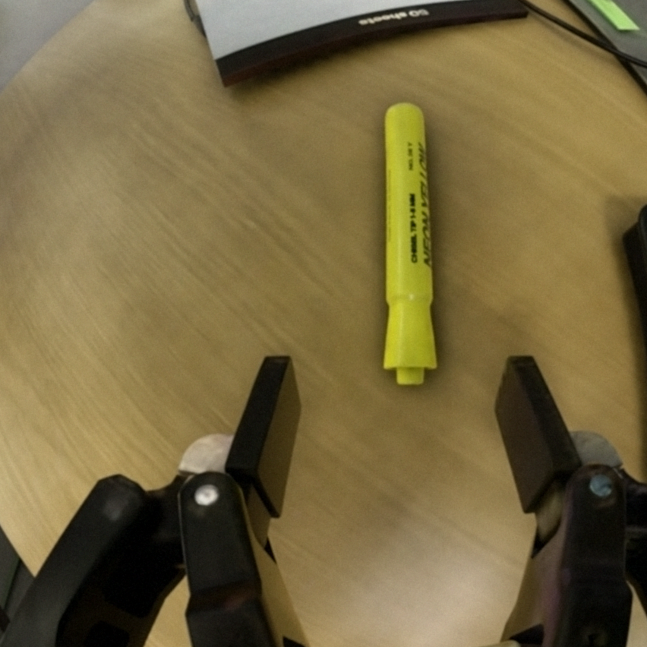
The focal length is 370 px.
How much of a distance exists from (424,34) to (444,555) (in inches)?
10.88

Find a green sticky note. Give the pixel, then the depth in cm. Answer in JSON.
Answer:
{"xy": [621, 20], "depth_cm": 13.8}

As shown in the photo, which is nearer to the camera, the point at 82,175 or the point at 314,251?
the point at 314,251

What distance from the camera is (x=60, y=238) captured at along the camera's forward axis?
0.181 metres

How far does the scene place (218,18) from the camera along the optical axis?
17.8 centimetres

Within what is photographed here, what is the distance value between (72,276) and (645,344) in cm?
29.0

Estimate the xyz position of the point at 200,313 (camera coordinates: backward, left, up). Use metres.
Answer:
(-0.155, 0.054, 0.004)

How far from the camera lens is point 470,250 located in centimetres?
14.1

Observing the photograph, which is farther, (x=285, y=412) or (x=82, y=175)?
(x=82, y=175)

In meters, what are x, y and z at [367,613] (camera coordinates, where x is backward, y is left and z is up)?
(-0.121, -0.012, -0.123)

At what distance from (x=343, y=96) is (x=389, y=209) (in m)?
0.082

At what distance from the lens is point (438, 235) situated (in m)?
0.144

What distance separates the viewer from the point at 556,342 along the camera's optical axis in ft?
0.421

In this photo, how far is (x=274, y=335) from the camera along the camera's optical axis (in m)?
0.148

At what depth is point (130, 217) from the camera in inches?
6.79

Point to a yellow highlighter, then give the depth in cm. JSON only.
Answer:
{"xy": [401, 265], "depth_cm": 12.6}

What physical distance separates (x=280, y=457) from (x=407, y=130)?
133 mm

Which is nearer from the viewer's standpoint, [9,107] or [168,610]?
[168,610]

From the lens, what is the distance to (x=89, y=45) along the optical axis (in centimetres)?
23.2
